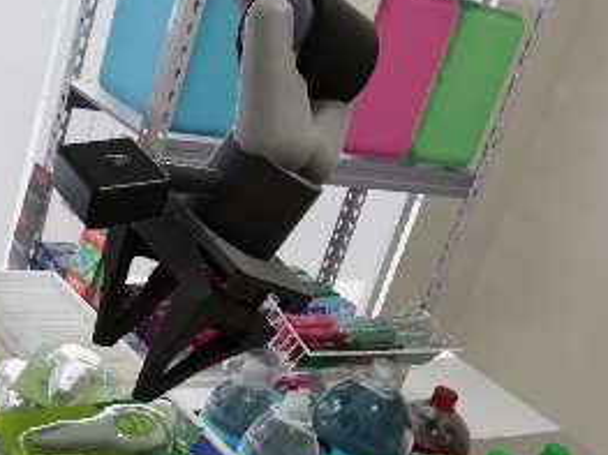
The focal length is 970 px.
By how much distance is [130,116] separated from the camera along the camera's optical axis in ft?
6.025

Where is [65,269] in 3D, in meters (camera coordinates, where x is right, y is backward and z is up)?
(-0.497, -1.983, -0.086)

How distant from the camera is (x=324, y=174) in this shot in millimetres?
498

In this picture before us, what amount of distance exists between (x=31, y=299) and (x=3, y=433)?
0.254 meters

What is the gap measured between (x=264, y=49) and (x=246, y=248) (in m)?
0.096

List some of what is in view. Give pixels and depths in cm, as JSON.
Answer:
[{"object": "green glue packet", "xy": [47, 439], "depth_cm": 50.9}]

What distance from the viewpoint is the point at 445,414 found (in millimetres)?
2104

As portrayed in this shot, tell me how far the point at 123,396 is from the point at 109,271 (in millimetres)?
173

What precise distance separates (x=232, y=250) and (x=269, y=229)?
0.023 m

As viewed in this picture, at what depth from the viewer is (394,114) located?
210.7cm

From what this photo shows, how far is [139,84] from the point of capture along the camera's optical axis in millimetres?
1828

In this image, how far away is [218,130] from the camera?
1.844m

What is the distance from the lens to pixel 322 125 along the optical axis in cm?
49.5

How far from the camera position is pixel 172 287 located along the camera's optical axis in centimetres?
54.7

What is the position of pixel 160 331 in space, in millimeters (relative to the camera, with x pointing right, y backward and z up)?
(-72, -482, -52)
